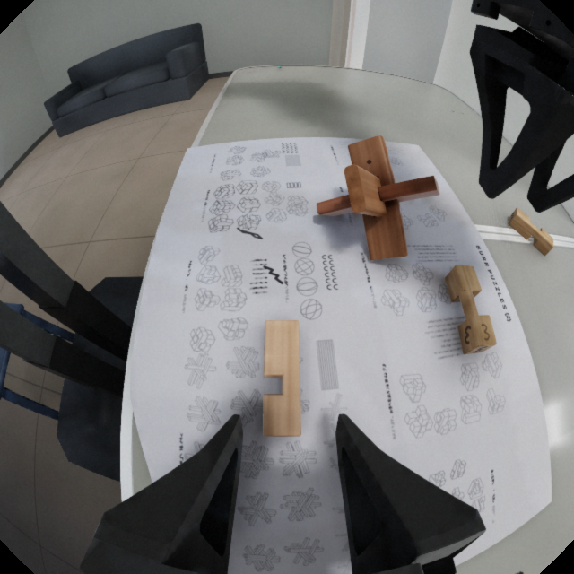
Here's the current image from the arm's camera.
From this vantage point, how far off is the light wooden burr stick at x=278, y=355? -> 5.2 inches
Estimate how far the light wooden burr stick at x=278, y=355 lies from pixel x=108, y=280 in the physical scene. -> 33.3 inches
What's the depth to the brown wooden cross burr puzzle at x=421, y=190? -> 5.6 inches
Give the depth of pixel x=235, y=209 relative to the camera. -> 8.4 inches
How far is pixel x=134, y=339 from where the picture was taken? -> 6.1 inches
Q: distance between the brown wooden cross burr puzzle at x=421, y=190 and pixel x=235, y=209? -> 5.7 inches
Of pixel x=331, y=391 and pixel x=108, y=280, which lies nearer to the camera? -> pixel x=331, y=391
